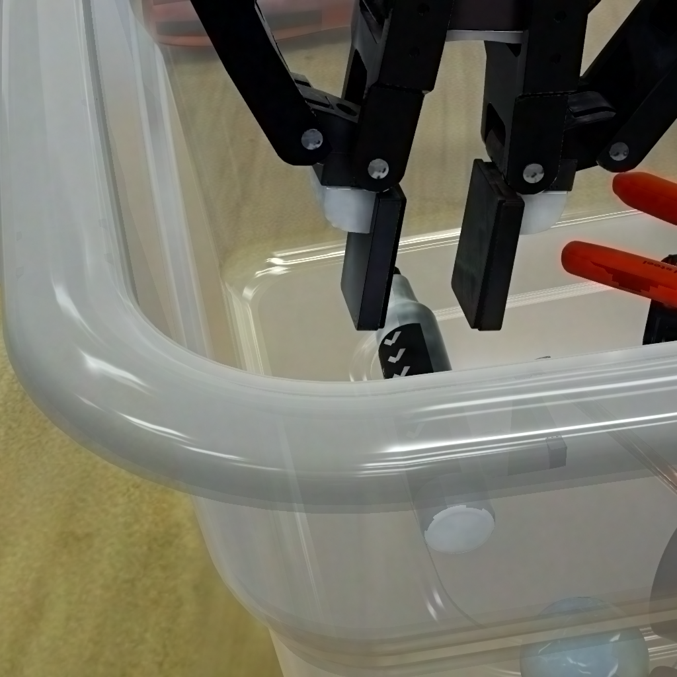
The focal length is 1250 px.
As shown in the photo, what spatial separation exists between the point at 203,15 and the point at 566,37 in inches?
2.96

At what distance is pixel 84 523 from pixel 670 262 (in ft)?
0.60

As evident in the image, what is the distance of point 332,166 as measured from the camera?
0.915 feet

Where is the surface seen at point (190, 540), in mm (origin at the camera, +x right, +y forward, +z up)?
(-36, 301, -49)

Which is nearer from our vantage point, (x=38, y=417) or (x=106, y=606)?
(x=106, y=606)

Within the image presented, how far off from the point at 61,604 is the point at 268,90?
126 millimetres

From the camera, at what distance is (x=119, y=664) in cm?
27.4

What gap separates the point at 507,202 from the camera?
28.7 centimetres

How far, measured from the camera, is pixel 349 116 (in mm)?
277

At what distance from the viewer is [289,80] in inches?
10.24

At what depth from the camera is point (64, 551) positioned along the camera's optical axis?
30.1cm

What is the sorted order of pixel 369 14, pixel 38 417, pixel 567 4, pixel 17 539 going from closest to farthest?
pixel 567 4
pixel 369 14
pixel 17 539
pixel 38 417

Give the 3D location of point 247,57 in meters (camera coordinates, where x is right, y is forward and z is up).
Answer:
(-0.019, 0.256, 0.057)

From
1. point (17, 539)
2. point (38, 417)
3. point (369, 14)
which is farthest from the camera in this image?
point (38, 417)

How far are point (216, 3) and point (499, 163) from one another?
78 mm

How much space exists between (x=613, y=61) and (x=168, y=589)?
0.16 metres

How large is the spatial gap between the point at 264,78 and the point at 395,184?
3.9 cm

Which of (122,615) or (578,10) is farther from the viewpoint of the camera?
(122,615)

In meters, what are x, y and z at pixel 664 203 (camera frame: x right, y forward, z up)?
(0.098, 0.376, 0.040)

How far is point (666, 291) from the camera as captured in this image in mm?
330

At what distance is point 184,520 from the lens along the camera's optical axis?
0.31 meters

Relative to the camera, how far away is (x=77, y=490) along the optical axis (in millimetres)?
317
